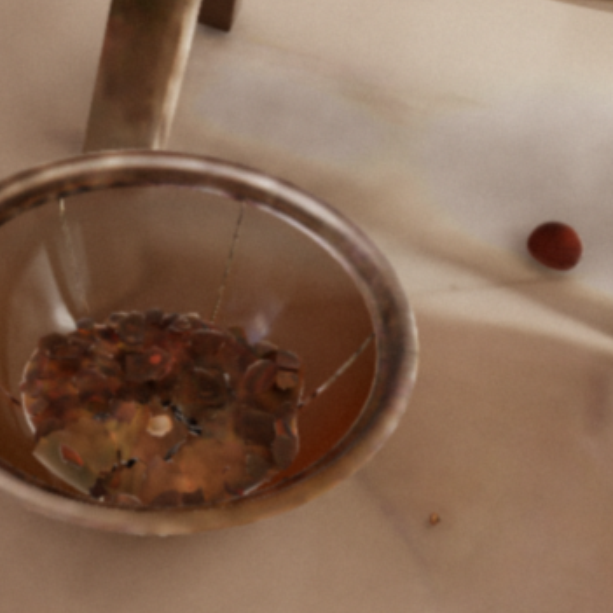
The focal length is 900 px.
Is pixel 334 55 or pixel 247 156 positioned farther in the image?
pixel 334 55

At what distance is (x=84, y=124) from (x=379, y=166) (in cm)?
19.5

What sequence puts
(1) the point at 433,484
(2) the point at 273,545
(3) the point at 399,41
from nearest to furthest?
(2) the point at 273,545
(1) the point at 433,484
(3) the point at 399,41

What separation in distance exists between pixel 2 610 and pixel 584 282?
37.7 centimetres

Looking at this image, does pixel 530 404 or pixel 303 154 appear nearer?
pixel 530 404

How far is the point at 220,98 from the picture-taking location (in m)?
0.63

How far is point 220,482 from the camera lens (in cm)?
37.2

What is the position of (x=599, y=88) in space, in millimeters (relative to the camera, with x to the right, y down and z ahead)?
(237, -176, 733)

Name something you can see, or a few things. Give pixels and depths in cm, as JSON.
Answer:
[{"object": "large brown bowl", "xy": [257, 262], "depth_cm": 43.2}, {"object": "reddish-brown flake", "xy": [96, 392], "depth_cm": 39.1}]

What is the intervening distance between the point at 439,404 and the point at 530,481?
59 millimetres

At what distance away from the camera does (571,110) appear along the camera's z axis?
700 millimetres

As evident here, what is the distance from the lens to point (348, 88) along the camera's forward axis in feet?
2.20

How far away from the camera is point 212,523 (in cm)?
28.9

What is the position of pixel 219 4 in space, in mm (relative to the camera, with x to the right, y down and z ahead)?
(-65, -226, 677)

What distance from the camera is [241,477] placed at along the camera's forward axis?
14.76 inches

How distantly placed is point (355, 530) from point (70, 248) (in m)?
0.18

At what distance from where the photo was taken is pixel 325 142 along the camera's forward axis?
615 millimetres

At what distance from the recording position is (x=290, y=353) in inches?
16.53
